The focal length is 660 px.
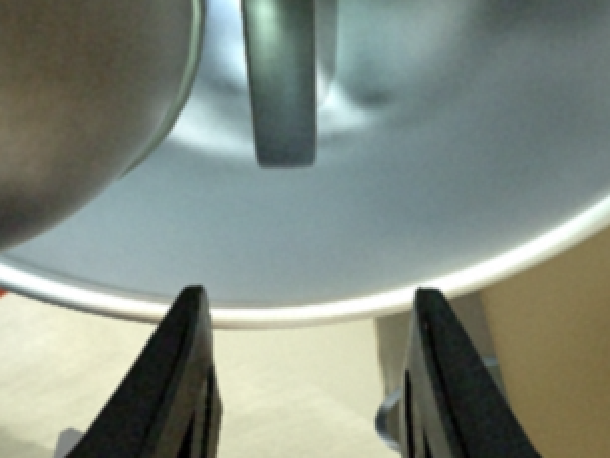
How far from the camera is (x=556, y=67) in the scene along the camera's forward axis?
0.214 m

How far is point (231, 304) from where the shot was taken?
0.326m

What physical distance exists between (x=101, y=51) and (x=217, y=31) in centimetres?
5.1

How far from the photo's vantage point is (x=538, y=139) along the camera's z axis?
24.0 centimetres

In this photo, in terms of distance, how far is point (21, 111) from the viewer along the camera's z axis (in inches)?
5.93

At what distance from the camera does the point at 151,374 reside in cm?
9.0

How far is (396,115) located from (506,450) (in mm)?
162

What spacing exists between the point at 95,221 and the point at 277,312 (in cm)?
10.4

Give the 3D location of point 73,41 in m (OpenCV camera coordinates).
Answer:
(-0.053, -0.043, 0.148)

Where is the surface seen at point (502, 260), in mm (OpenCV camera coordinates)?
(91, 13, 305)

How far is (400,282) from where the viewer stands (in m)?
0.313

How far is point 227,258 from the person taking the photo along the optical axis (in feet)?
0.943

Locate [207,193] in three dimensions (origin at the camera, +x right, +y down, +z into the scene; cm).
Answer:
(-3.7, -1.4, 25.4)

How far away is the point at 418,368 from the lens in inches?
3.86

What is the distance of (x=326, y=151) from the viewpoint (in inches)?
9.36

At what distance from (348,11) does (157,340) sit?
0.131m
